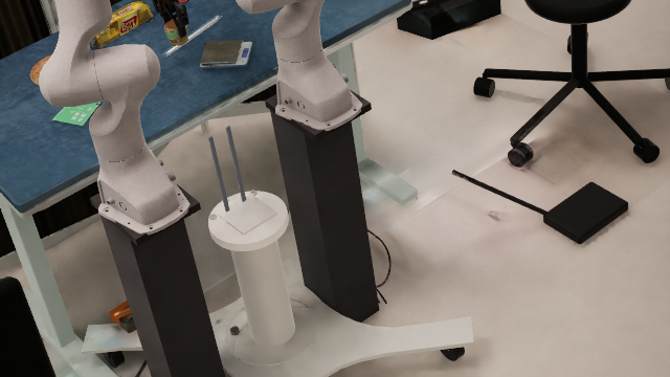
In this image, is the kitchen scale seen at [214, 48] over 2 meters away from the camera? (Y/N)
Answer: Y
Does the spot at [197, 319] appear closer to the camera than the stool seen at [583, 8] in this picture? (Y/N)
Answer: Y
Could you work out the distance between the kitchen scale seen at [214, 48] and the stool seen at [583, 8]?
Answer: 1.13 meters
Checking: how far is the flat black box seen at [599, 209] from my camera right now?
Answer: 3.90 meters
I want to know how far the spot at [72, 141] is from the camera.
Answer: 3.30 meters
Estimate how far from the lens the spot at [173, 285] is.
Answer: 3.20 meters
